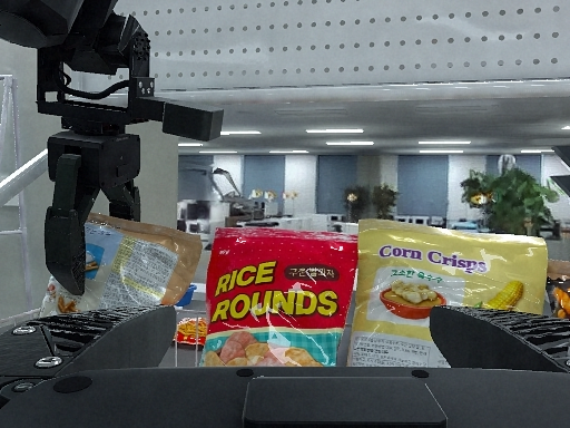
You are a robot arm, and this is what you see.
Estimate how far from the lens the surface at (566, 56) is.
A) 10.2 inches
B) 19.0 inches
B
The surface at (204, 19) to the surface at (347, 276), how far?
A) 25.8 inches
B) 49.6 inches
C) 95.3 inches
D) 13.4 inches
D
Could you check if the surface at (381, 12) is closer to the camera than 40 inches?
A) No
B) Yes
B
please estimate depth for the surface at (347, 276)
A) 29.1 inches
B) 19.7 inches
B
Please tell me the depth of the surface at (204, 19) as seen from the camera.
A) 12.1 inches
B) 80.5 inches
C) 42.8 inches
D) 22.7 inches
D
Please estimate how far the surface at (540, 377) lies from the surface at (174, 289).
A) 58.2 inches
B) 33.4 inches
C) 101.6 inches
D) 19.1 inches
D
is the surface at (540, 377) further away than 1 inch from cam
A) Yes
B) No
A
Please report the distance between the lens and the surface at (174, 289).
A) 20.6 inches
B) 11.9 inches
A
